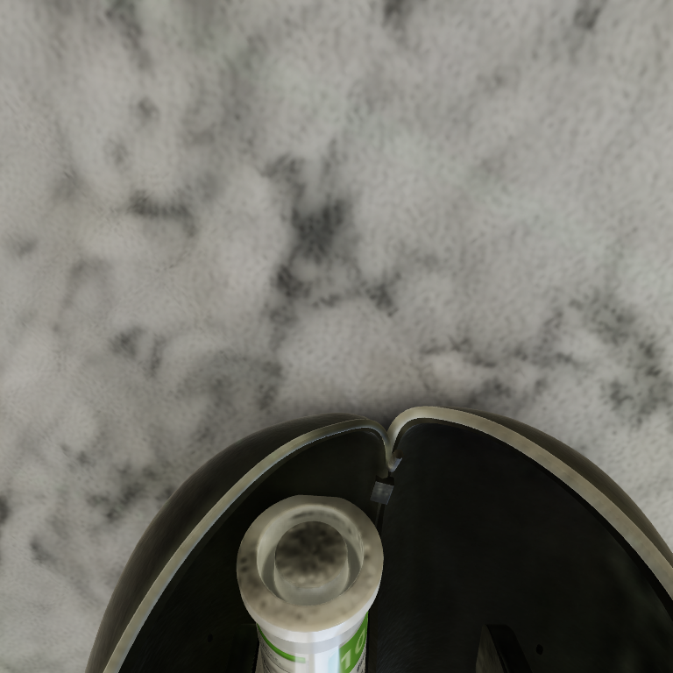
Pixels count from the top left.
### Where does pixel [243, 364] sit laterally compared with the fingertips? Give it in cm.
3.5 cm to the left

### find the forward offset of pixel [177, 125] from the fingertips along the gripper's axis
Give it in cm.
2.0 cm

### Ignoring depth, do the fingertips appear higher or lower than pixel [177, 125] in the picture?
lower

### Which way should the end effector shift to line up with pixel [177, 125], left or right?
left

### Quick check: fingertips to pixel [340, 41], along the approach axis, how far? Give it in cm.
2.0 cm

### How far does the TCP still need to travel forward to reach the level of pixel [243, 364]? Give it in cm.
2.0 cm

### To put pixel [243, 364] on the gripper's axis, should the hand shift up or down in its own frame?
up

